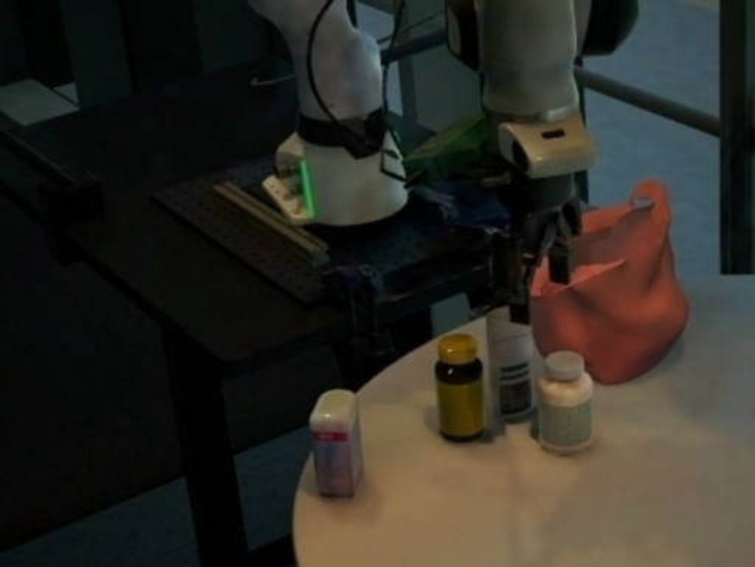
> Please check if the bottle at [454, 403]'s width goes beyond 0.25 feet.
No.
